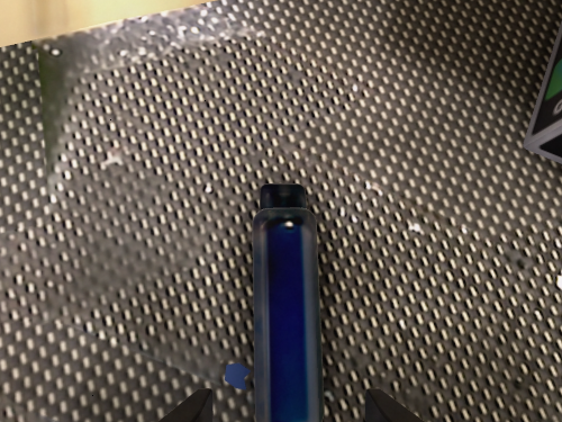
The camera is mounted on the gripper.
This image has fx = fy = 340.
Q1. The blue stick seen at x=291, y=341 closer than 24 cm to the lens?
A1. Yes

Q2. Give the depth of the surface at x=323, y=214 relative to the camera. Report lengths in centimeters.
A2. Around 16.4 cm

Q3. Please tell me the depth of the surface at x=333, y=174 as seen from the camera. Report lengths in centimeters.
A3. Around 16.9 cm

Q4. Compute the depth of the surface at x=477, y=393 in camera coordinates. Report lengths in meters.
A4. Around 0.148 m

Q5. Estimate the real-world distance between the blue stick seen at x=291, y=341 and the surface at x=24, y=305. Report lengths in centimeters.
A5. Around 12.0 cm

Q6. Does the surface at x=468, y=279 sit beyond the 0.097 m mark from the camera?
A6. Yes

